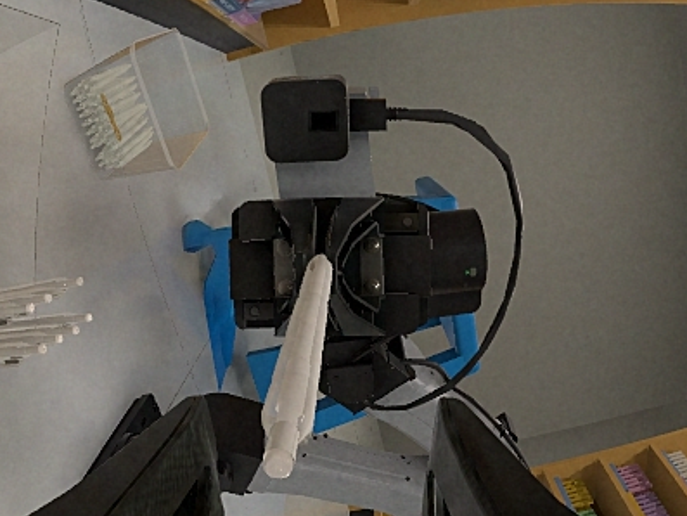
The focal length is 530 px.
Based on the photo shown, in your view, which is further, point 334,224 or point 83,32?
point 83,32

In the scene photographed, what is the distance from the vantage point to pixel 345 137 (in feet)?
0.852

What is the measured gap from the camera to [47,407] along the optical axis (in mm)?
397

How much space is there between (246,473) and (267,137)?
307mm

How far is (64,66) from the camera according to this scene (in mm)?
543

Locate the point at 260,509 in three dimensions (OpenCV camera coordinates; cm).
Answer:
(-15.1, 44.7, 87.2)

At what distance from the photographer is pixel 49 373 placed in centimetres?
41.4

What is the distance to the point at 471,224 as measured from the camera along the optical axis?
343mm

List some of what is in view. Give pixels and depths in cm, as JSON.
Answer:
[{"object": "pen", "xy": [300, 383], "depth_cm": 9.1}, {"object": "transparent container", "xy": [144, 129], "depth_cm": 54.4}]

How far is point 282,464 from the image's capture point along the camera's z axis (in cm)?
7.2

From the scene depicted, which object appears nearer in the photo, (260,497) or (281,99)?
(281,99)

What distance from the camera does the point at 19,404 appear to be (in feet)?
1.188

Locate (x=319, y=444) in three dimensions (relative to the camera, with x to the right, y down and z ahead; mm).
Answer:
(-23, 171, 472)

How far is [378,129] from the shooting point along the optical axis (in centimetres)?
26.9

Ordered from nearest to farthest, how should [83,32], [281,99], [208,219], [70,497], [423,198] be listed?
1. [70,497]
2. [281,99]
3. [83,32]
4. [423,198]
5. [208,219]

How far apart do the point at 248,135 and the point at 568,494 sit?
5.346 feet

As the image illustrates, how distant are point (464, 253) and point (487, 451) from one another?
0.919 ft
